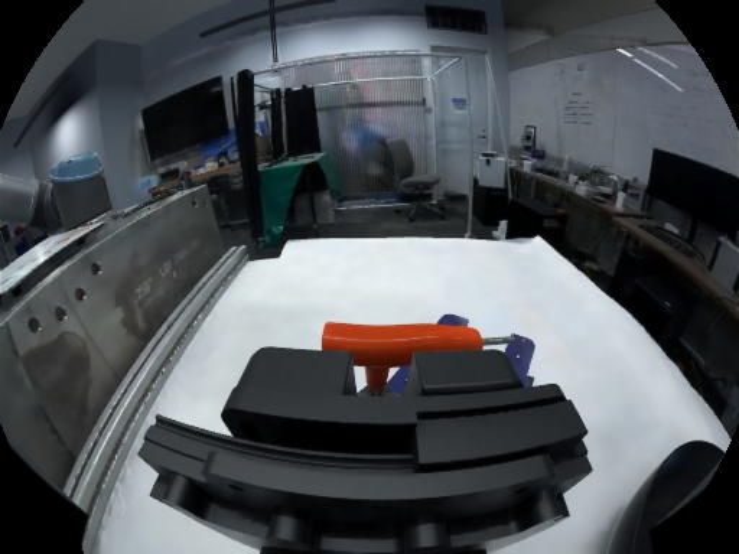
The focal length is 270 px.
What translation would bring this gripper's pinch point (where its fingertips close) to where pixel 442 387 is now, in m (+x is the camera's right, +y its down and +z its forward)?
(0.009, -0.048, -0.111)

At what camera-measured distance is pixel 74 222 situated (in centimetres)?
27.0

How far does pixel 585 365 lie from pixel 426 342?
29.4 cm

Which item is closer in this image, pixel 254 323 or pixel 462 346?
pixel 462 346

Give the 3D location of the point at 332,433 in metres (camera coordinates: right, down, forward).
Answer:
(-0.006, 0.026, 0.040)

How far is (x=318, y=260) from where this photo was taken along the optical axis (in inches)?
21.93

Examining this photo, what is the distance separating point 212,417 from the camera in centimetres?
24.6

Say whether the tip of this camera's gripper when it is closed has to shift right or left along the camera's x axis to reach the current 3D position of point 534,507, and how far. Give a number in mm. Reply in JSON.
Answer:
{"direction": "right", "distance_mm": 22}

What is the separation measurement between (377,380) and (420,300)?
0.965ft

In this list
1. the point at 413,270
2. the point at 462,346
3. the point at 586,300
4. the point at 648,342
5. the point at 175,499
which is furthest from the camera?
the point at 413,270

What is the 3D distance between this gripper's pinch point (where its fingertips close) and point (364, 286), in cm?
31.0

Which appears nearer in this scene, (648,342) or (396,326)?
(396,326)

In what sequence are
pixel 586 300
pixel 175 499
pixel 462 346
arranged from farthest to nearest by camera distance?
pixel 586 300 → pixel 462 346 → pixel 175 499

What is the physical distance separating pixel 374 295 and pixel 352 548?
40.7 cm

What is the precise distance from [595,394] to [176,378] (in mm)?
528

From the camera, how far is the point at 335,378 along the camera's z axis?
4.3 cm

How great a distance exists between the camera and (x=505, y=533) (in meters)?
0.027

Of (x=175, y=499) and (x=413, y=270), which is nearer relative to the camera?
(x=175, y=499)

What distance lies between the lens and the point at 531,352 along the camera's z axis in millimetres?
195

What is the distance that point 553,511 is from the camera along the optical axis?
0.024m

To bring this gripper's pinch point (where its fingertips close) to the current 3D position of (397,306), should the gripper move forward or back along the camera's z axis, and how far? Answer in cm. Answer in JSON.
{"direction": "forward", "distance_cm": 25.0}

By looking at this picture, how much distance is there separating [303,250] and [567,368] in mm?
546

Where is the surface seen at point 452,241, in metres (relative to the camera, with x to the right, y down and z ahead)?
(0.179, -0.076, 0.569)

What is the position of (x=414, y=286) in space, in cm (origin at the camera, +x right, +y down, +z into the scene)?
(7.5, 1.5, 44.5)

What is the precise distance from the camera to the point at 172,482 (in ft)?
0.090

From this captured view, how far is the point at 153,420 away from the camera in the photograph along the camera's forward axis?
23.1cm
